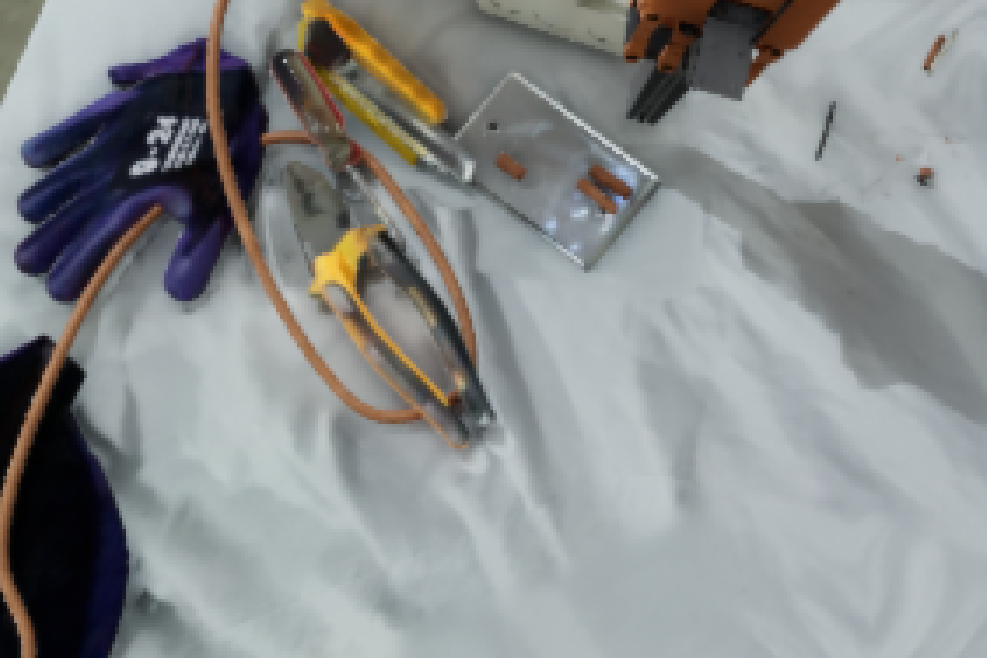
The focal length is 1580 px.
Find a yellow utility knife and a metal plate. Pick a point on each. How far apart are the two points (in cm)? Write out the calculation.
Yellow utility knife: pixel (383, 106), depth ≈ 91.8 cm
Metal plate: pixel (575, 218), depth ≈ 91.0 cm
Gap across the image ≈ 13.0 cm
Depth gap = 91.8 − 91.0 = 0.8 cm
Distance = √(gap across the image² + depth gap²) = √(13.0² + 0.8²) = 13.0 cm
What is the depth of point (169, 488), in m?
0.88
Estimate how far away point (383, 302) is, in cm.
90.3
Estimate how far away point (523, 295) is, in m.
0.91
